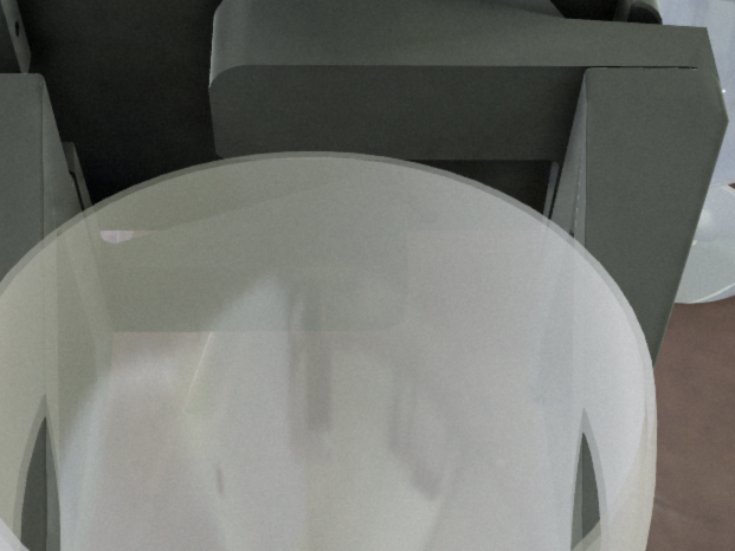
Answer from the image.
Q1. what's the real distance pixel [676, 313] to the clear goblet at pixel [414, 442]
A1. 8.7 inches

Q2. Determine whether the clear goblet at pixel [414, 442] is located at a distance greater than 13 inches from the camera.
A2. Nope.

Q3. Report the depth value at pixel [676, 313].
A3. Estimated at 15.5 inches.

